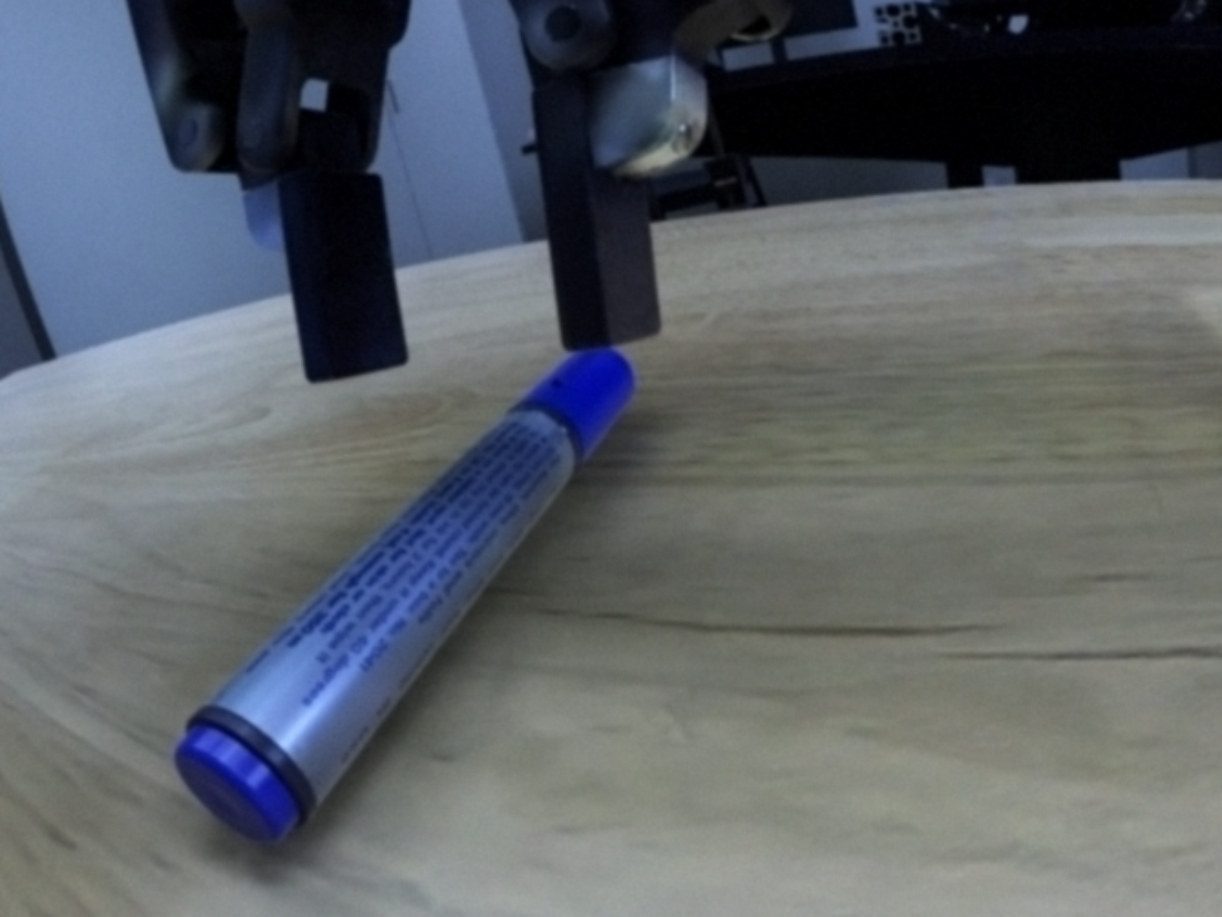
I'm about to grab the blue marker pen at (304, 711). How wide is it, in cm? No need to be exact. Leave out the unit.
2

